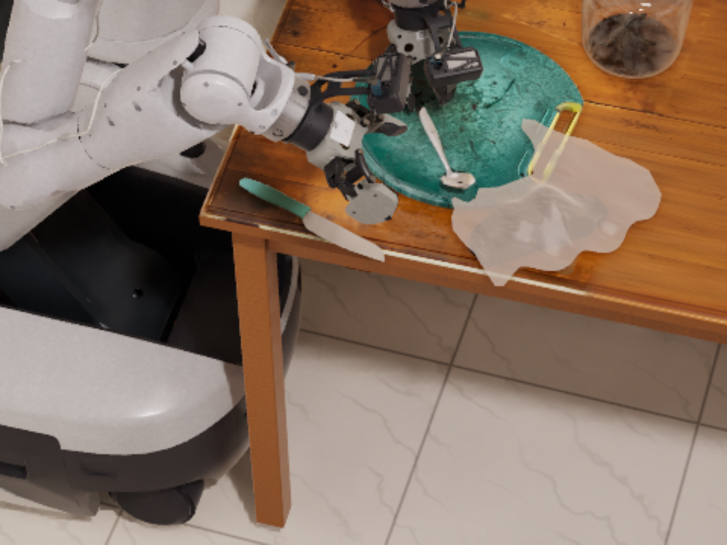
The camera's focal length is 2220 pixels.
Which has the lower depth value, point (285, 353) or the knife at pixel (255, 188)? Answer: The knife at pixel (255, 188).
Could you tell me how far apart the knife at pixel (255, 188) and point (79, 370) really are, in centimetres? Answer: Around 53 cm.
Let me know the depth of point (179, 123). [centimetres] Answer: Around 243 cm.
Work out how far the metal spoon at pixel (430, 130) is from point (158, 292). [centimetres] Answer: Around 72 cm.
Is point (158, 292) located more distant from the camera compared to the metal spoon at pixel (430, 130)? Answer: Yes.
